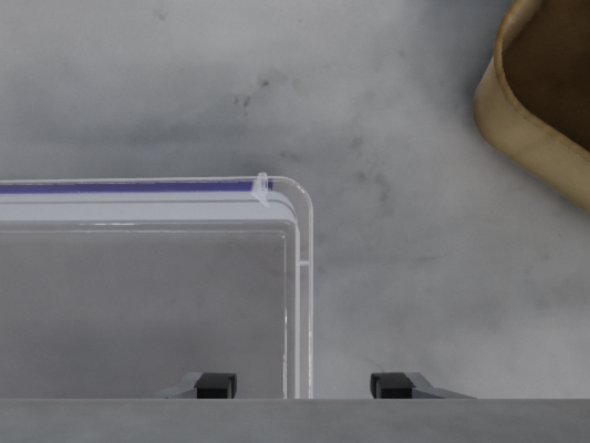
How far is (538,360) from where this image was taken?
197mm

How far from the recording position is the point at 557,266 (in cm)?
19.9

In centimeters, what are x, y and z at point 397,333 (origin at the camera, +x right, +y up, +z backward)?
(5.0, -5.4, -20.5)

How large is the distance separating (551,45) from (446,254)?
110mm

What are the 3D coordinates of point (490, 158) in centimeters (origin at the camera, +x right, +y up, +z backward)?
(9.5, 3.0, -20.5)

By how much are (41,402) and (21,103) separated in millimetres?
213

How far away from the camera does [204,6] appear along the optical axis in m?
0.226

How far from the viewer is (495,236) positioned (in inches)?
7.98

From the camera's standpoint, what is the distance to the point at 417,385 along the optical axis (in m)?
0.114

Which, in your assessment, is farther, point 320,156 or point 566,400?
point 320,156

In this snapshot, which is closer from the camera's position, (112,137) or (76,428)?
(76,428)

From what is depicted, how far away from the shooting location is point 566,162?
0.165 metres

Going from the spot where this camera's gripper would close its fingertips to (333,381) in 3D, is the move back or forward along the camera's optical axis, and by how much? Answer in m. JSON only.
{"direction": "forward", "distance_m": 0.076}

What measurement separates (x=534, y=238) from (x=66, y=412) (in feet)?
0.659

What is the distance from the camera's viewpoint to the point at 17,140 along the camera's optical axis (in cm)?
23.3

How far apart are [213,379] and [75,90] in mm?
187

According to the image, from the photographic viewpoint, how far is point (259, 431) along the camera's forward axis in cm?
6.6

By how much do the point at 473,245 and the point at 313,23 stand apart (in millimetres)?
138

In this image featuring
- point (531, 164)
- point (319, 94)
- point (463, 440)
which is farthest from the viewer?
point (319, 94)

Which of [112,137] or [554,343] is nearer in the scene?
[554,343]

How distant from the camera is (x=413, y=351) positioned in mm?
204

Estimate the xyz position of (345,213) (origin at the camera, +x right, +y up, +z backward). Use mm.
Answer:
(26, 4, -211)

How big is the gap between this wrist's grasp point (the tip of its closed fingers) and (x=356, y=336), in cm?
8.1

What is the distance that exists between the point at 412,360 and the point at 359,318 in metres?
0.032

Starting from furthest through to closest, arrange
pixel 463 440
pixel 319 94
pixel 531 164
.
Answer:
pixel 319 94
pixel 531 164
pixel 463 440

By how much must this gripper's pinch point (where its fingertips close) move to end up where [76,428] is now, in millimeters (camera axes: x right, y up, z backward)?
(-37, 22, 65)

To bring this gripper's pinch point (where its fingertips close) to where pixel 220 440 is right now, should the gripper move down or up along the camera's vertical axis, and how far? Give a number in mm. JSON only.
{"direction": "up", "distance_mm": 22}
